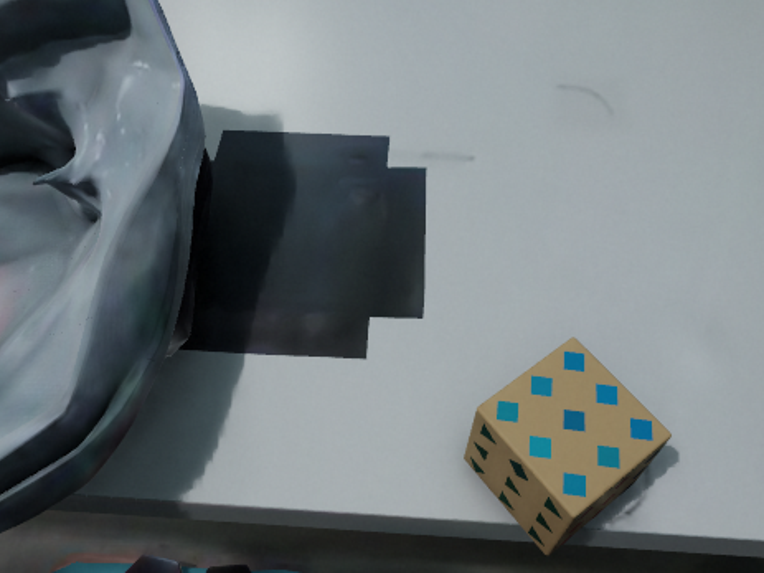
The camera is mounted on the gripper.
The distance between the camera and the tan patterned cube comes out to 32.4 centimetres.
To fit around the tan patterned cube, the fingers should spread 7.8 centimetres.
